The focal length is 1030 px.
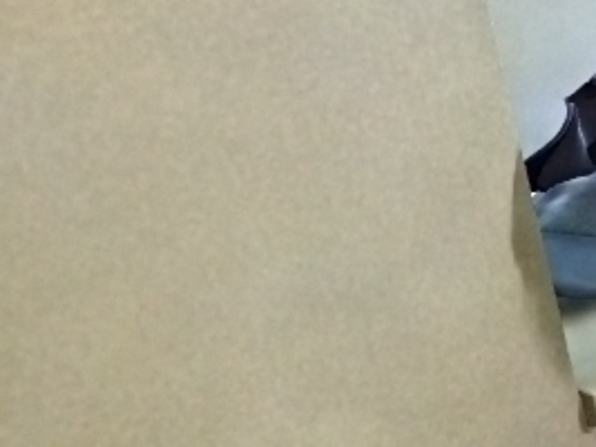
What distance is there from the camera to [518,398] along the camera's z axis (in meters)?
0.649

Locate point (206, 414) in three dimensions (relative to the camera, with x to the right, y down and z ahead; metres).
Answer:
(-0.048, 0.102, 0.570)

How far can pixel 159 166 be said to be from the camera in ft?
1.791

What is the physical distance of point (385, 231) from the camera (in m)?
0.599

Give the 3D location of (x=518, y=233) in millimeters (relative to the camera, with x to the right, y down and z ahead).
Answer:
(138, 7, 635)

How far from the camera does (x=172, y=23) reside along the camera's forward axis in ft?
1.772

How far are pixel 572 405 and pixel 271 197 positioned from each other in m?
0.255

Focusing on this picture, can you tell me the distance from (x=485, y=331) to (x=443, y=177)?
102mm

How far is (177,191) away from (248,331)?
0.087 m

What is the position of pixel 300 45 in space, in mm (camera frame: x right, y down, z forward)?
(2, -97, 567)

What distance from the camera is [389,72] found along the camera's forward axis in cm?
58.9

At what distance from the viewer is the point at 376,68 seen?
23.06 inches

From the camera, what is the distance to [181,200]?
0.552 metres

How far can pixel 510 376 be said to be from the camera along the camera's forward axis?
64.4 cm

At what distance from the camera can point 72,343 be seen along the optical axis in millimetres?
540
